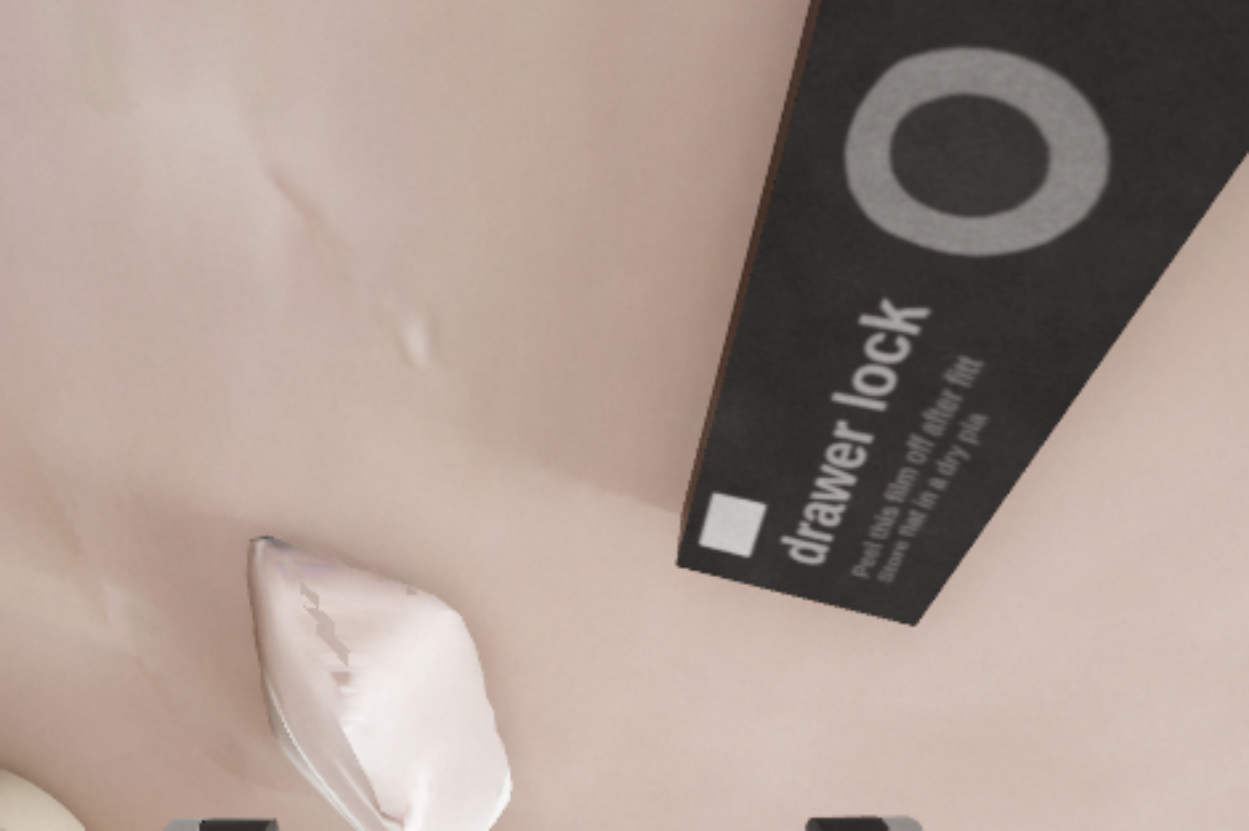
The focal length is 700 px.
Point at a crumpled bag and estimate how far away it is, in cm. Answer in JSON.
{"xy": [378, 704], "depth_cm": 17.7}
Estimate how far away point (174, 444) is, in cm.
21.8
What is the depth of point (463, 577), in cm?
21.3
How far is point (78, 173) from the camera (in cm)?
17.8
